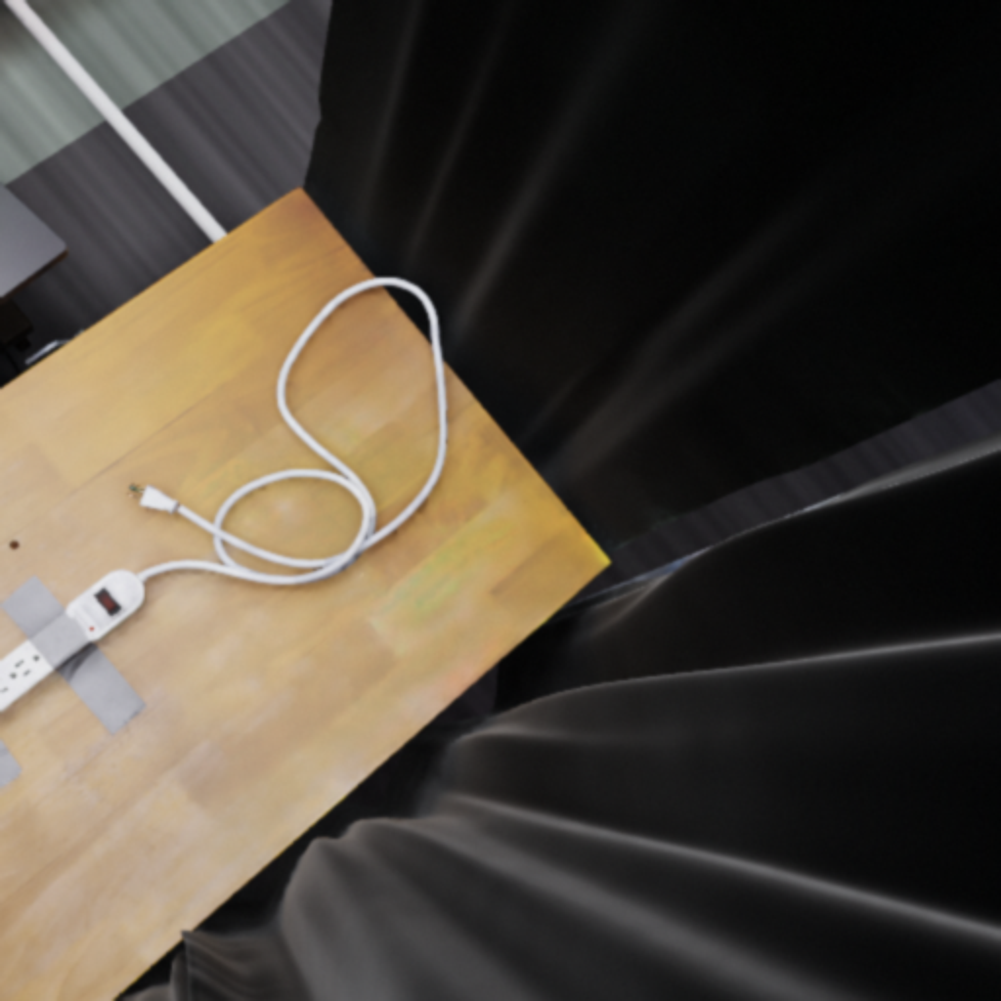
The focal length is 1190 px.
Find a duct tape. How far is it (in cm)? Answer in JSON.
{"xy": [88, 663], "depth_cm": 129.8}
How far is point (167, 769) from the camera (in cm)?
129.7
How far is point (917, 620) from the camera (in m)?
0.739
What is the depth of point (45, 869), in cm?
125.3
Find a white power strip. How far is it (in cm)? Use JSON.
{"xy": [126, 591], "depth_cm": 129.1}
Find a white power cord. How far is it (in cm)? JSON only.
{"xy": [331, 564], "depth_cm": 135.0}
